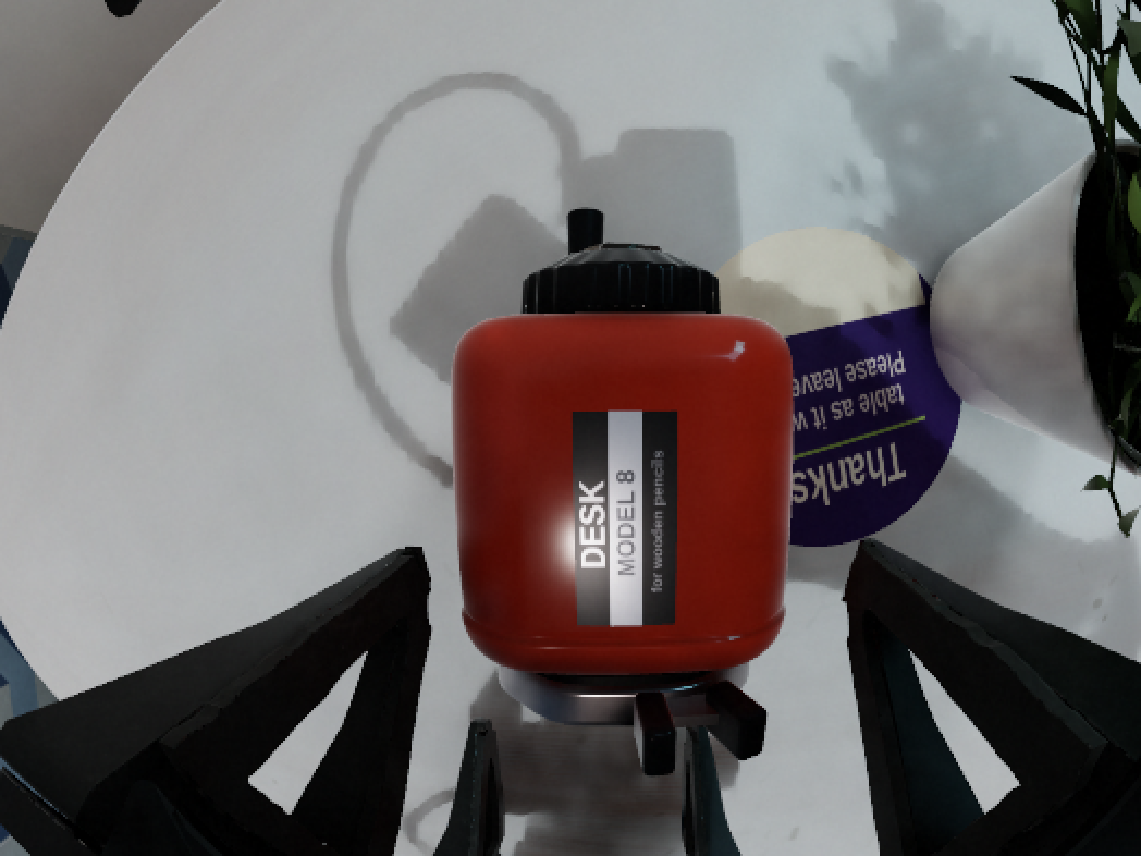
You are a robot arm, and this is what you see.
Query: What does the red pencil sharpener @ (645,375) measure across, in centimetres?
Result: Probably around 5.7 centimetres.
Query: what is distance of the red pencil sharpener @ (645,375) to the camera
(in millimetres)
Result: Roughly 82 millimetres from the viewpoint.
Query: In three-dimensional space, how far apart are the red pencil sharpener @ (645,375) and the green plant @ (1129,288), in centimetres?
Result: Around 14.5 centimetres, point to point.
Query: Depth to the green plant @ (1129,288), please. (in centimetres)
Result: Around 10.4 centimetres.
